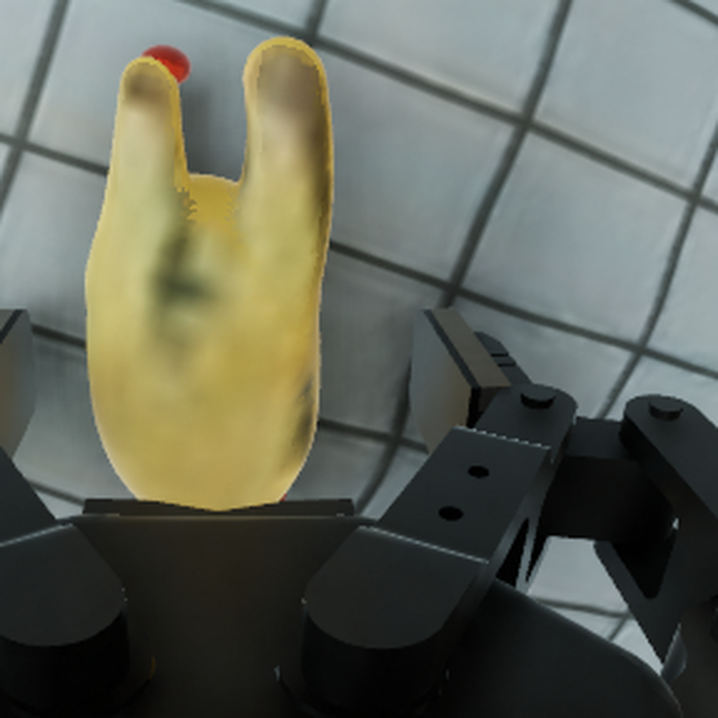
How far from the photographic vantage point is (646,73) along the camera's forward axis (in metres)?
0.160

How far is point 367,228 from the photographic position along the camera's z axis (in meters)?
0.165

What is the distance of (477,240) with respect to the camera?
0.170 metres

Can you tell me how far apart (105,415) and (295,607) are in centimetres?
7.2

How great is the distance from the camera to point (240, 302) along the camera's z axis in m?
0.127

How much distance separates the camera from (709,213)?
175 millimetres

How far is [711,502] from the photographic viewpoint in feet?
0.305

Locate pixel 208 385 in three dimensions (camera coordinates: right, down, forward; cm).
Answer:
(-2.4, 0.4, 12.9)

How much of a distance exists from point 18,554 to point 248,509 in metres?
0.031

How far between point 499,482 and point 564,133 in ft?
0.322

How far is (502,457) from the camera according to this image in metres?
0.093

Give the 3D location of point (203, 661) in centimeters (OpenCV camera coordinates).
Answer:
(-1.3, 2.7, 6.9)

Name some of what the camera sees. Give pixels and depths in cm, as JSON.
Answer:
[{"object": "yellow rubber chicken", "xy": [248, 335], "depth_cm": 12.8}]

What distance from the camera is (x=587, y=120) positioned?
16.2 centimetres

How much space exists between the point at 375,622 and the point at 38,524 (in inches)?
1.34

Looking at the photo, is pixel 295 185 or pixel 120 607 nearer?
pixel 120 607
